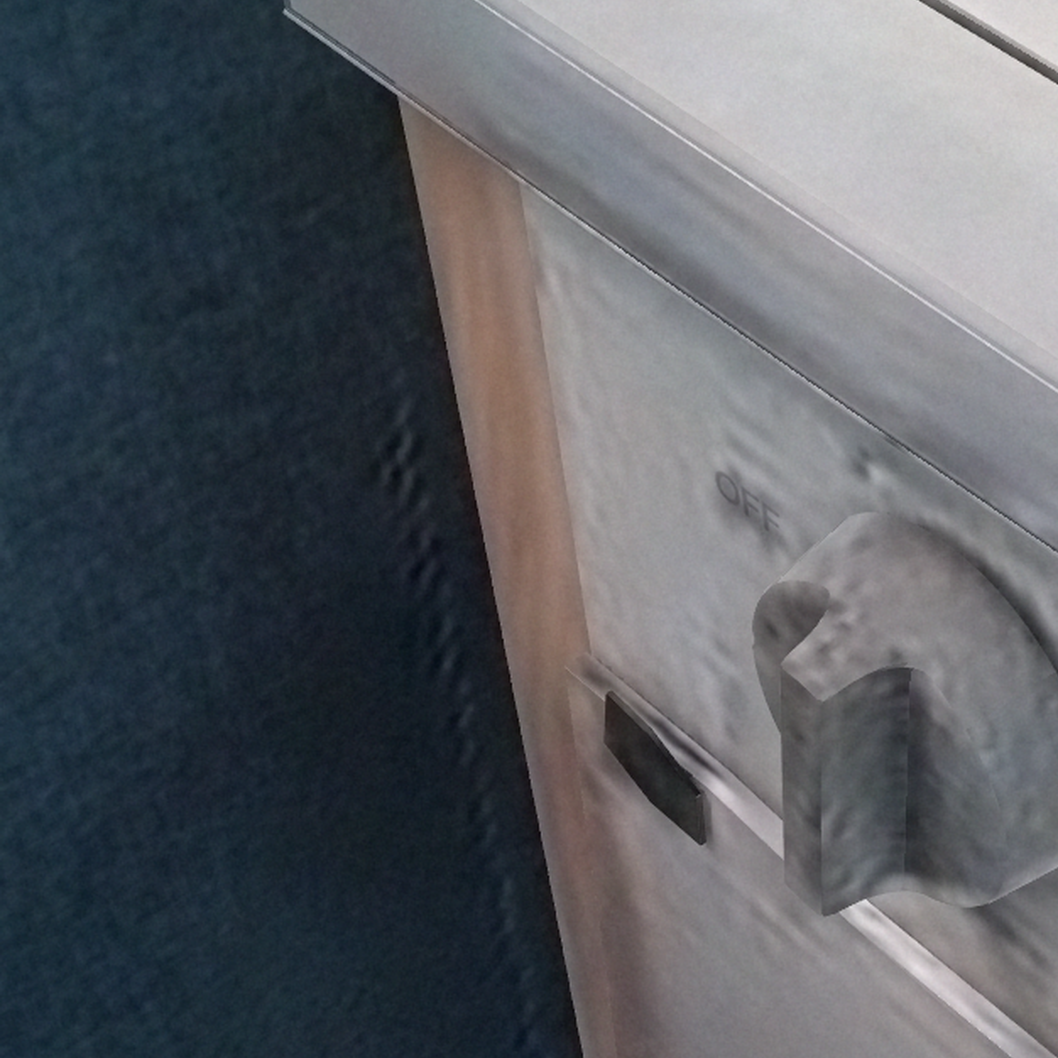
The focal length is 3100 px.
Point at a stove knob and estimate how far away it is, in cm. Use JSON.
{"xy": [960, 759], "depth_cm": 31.0}
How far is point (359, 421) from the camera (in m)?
0.58
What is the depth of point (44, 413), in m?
0.53
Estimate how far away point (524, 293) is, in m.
0.36
